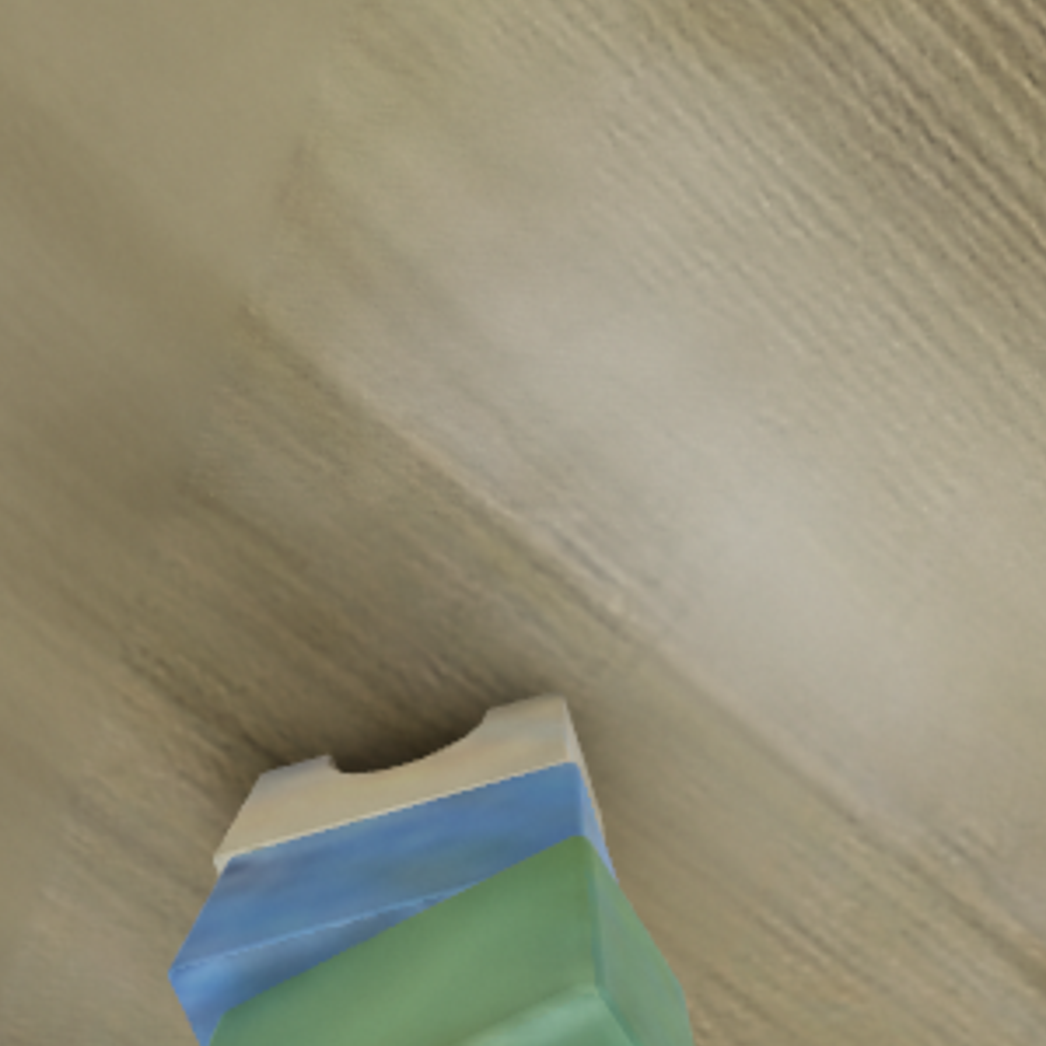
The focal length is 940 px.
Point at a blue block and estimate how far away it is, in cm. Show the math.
Pixel: (421, 844)
Edges: (168, 975), (587, 796)
Span in the image = √((587 - 168)² + (975 - 796)²) = 456 px
Physical span ≈ 6.3 cm
Depth = focal length × physical span / span in the image = 940 × 6.3 / 456 = 13.0 cm
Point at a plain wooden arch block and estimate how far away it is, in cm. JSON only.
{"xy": [323, 802], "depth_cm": 16.4}
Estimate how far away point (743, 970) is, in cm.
19.7
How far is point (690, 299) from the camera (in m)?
0.165
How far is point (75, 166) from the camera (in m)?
0.159
